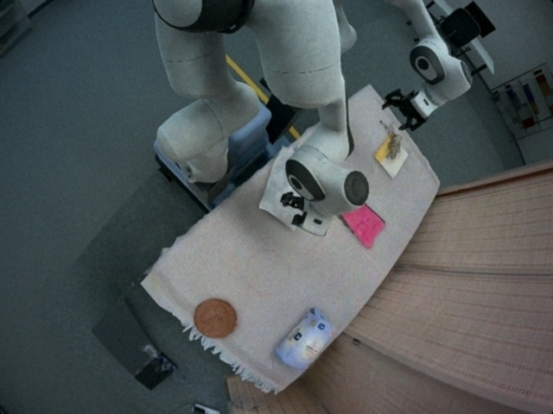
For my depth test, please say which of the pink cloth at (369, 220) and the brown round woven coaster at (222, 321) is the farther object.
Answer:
The pink cloth is more distant.
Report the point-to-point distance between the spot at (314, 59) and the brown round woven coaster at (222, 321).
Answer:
My estimate is 81.1 cm.
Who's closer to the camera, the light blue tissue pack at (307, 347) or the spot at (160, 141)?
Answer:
Looks like the spot at (160, 141).
